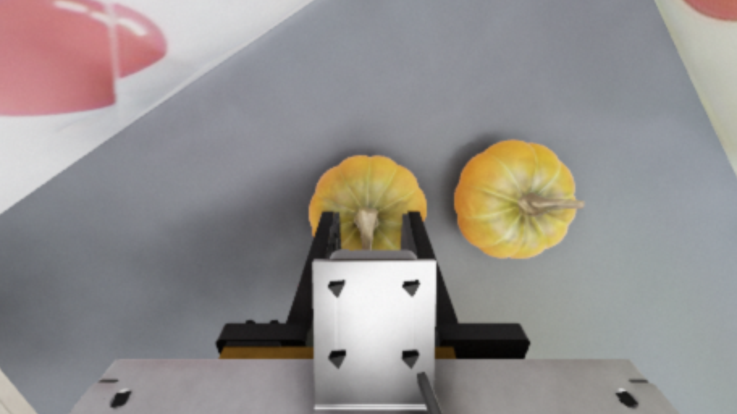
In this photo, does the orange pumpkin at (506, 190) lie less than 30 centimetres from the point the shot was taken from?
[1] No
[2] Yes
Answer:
[2] Yes
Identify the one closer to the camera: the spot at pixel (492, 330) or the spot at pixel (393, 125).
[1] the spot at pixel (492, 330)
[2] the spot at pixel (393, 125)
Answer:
[1] the spot at pixel (492, 330)
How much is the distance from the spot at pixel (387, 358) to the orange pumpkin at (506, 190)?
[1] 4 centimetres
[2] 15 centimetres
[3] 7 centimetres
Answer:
[2] 15 centimetres
